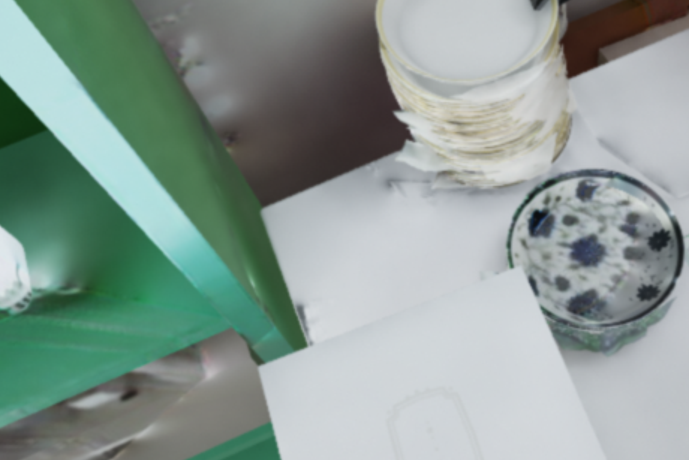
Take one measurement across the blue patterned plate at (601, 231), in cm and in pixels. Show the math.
True span ~ 18.4 cm
Edges: (546, 179), (647, 314)
Apparent span = sqrt((647 - 546)**2 + (314 - 179)**2) = 169 px
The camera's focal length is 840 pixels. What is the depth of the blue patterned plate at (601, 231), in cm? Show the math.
Depth = focal length * true span / apparent span = 840 * 18.4 / 169 = 91.5 cm
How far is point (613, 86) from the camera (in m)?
1.08
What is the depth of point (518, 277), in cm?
58.1
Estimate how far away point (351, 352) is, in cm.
57.0
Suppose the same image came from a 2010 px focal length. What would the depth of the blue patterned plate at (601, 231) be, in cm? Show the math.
Depth = focal length * true span / apparent span = 2010 * 18.4 / 169 = 218.8 cm
